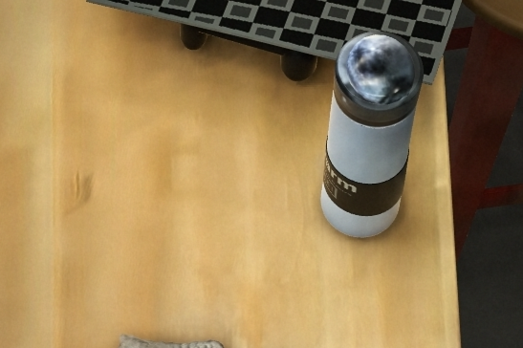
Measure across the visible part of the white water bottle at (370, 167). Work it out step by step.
Physical size ≈ 7.2 cm
Edge pixels: (324, 160), (406, 173)
Size in the image = sqrt((406 - 324)^2 + (173 - 160)^2) = 83 px
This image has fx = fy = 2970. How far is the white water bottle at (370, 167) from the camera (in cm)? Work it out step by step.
Distance from the camera = focal length * physical size / size in the image = 2970 * 7.2 / 83 = 257.6 cm
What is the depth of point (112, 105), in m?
2.71
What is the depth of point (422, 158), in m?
2.71
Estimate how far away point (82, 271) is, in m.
2.63
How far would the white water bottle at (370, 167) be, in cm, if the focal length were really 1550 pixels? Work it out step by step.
Distance from the camera = focal length * physical size / size in the image = 1550 * 7.2 / 83 = 134.5 cm
